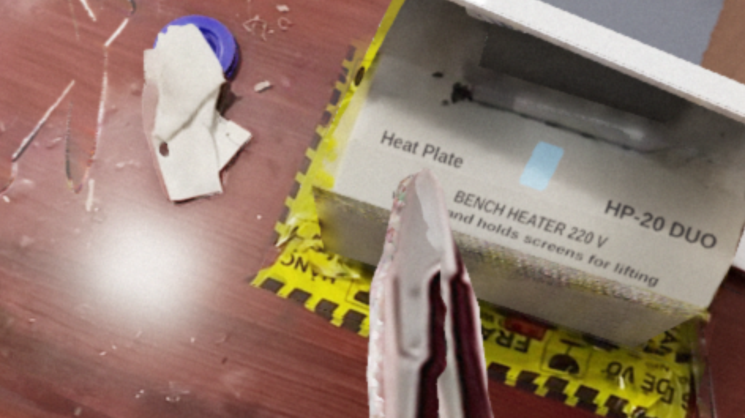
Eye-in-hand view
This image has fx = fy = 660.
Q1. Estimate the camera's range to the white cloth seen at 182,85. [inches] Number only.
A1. 14.8

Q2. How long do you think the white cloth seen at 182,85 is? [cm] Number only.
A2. 9.0

